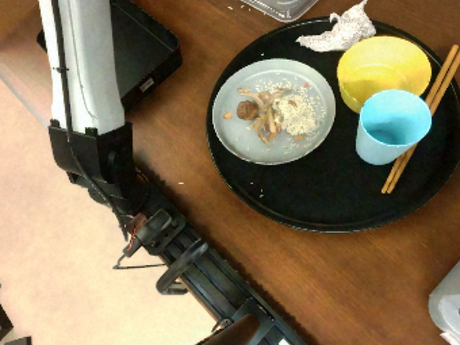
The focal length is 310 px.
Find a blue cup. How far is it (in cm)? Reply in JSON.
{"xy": [382, 138], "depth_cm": 44.0}
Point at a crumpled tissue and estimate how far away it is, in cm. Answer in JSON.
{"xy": [355, 33], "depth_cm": 48.9}
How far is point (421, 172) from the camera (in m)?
0.417
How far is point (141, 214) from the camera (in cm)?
43.1
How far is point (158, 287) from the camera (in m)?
0.404
